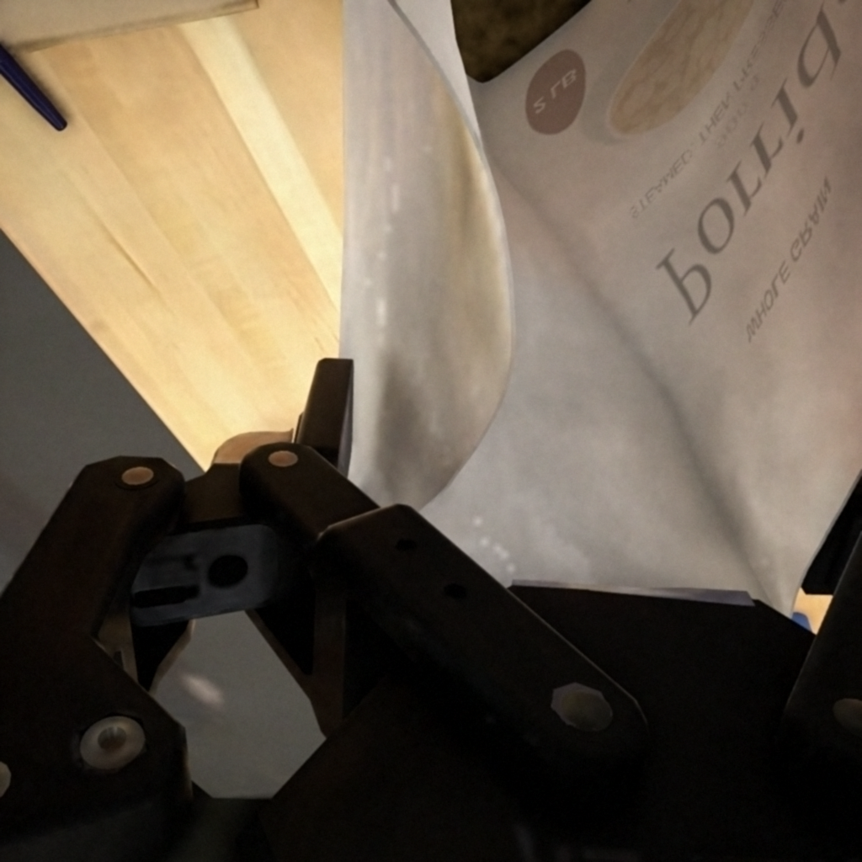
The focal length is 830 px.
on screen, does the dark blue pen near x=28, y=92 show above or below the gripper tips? above
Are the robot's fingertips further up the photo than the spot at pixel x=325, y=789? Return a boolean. true
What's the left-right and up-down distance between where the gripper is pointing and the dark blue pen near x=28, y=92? left by 23.3 centimeters, up by 2.3 centimeters
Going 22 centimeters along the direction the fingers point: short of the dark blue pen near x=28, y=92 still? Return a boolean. true
